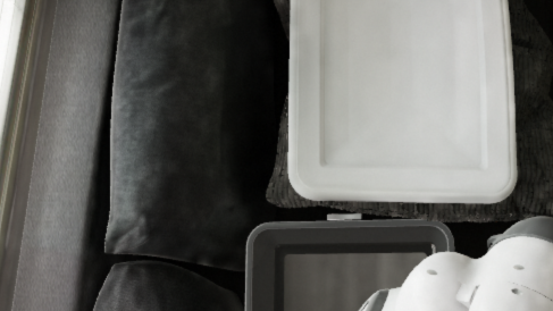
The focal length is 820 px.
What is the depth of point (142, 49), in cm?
146.5
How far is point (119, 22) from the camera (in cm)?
155.9
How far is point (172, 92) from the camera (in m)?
1.45
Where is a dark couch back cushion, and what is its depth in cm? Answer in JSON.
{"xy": [190, 133], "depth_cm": 144.9}
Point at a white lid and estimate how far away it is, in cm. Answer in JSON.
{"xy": [407, 98], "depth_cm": 152.7}
